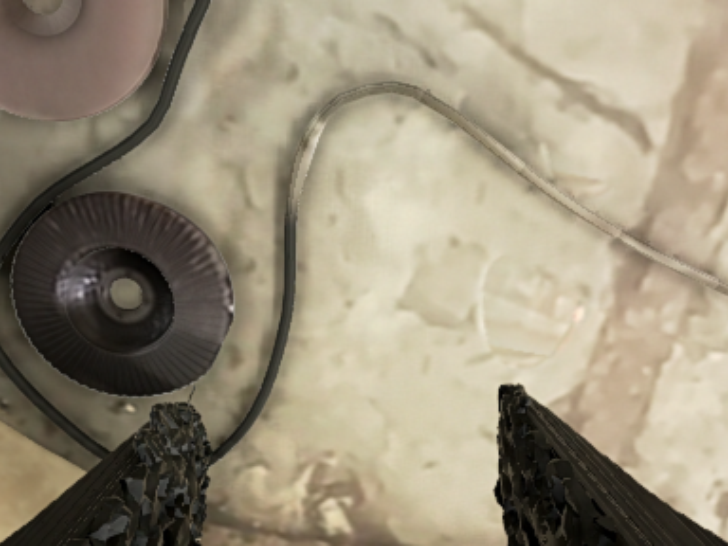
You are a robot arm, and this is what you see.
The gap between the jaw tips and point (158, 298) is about 230 millimeters.
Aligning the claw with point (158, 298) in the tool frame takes 95 millimeters to the left and 98 millimeters down.
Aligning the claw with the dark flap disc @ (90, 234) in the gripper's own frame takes 119 millimeters to the left and 60 millimeters down.
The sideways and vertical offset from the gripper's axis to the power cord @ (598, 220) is 118 millimeters to the right and 60 millimeters down.
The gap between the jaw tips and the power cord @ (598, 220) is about 230 millimeters.
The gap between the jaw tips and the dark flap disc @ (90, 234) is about 226 millimeters.
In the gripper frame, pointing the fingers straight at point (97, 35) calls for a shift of 106 millimeters to the left and 21 millimeters up.
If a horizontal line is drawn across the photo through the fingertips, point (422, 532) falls below it.
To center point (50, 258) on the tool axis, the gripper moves 139 millimeters to the left and 72 millimeters down.
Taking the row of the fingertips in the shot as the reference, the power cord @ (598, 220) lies above it.
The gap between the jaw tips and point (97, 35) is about 236 millimeters.
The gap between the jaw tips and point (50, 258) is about 238 millimeters.
